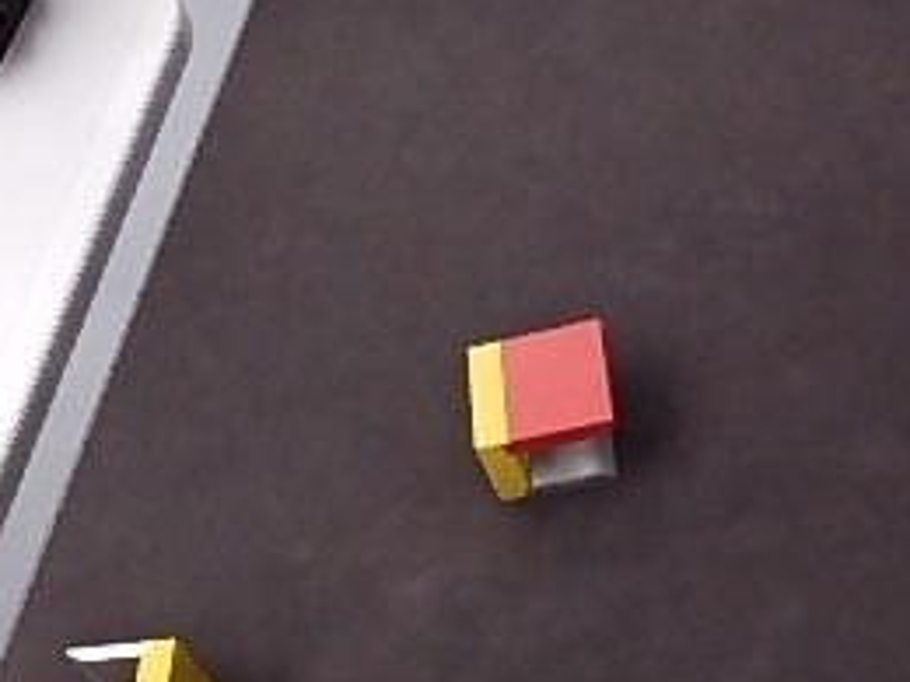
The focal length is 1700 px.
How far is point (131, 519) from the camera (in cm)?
38.9
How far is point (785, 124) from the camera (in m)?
0.388
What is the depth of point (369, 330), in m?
0.398
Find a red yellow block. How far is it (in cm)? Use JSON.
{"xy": [533, 414], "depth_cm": 33.8}
